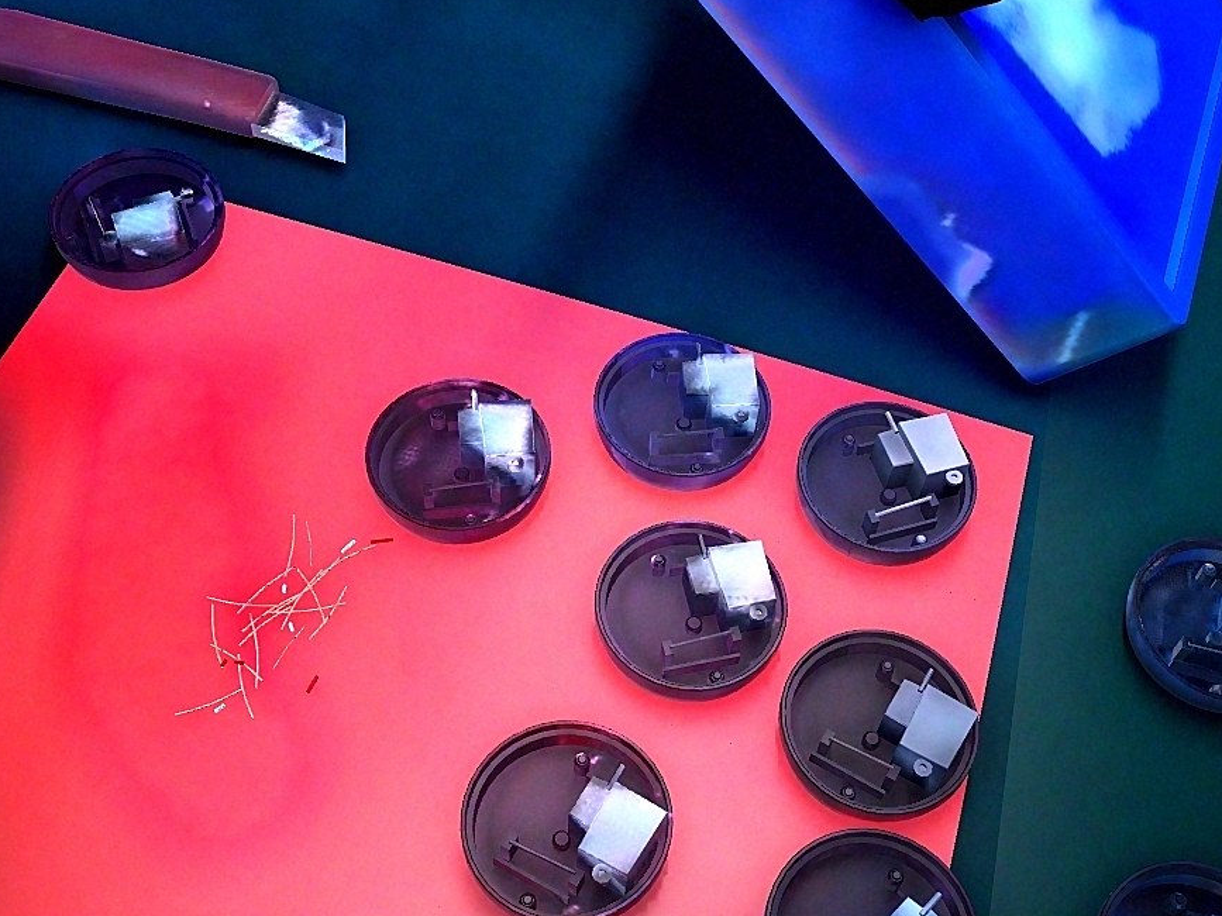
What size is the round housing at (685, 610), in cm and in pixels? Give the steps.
Actual size ~ 6.4 cm
Edges: (594, 610), (787, 610)
Apparent size = 787 - 594 = 193 px
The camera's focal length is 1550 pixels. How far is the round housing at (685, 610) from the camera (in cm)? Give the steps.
Distance from the camera = focal length * actual size / apparent size = 1550 * 6.4 / 193 = 51.4 cm
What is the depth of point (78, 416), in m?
0.554
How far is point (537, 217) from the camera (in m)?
0.627
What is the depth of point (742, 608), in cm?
50.3
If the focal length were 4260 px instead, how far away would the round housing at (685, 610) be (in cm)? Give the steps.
Distance from the camera = focal length * actual size / apparent size = 4260 * 6.4 / 193 = 141.3 cm
